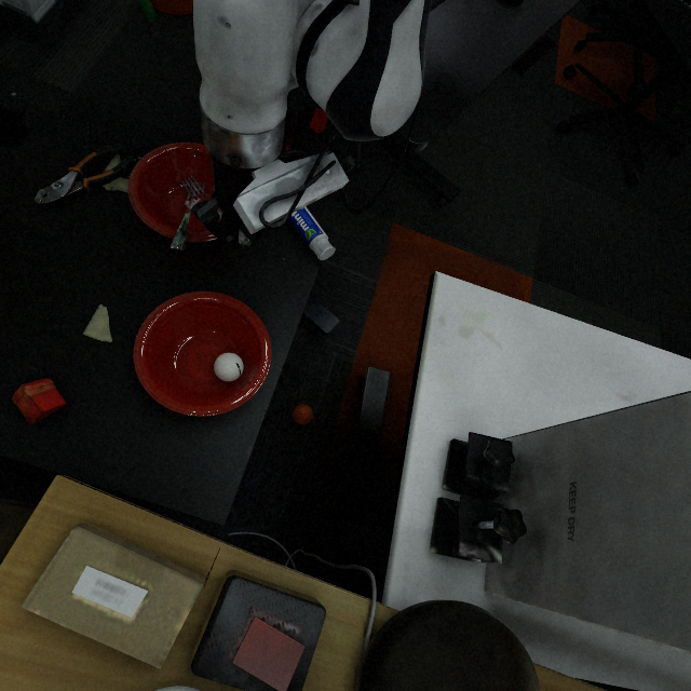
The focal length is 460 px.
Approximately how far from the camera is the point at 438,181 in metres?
1.771

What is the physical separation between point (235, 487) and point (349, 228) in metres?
1.269

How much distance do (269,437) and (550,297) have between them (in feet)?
4.056

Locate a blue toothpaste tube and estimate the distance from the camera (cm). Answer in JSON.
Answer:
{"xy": [313, 233], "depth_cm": 73.5}

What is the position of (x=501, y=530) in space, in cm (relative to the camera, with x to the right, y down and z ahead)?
(20.8, 24.7, 61.3)

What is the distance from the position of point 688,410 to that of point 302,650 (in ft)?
1.607

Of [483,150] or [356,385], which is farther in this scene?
[483,150]

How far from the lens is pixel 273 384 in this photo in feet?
2.201

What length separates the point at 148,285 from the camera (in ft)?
2.205

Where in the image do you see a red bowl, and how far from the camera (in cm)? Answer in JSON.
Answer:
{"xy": [189, 384], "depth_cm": 63.8}

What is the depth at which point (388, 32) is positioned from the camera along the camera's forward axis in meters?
0.367

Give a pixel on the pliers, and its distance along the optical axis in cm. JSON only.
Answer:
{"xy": [66, 189], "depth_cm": 67.6}

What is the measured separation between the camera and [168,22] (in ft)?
6.002

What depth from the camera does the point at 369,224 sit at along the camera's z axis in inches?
68.31

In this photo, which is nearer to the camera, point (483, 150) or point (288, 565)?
point (288, 565)

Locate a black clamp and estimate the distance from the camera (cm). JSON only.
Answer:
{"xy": [479, 533], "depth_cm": 69.2}

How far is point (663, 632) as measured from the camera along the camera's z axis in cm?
44.6

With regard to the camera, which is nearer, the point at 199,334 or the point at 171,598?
the point at 171,598

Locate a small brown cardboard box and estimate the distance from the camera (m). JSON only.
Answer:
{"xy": [106, 582], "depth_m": 0.482}

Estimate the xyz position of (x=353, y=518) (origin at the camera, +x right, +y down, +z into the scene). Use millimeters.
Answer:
(23, 494, 1308)

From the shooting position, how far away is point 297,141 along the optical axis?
934mm

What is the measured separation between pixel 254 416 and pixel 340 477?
2.611 ft
